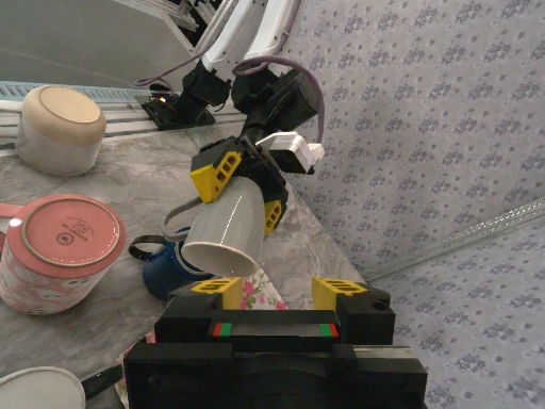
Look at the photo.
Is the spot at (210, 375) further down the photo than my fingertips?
yes
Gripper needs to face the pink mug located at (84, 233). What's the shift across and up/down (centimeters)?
left: 18.0 cm / up: 2.2 cm
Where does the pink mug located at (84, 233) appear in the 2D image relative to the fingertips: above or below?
above
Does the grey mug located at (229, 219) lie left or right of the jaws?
left
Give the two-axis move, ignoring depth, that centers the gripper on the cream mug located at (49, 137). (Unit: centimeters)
left: 27.9 cm / up: 11.5 cm
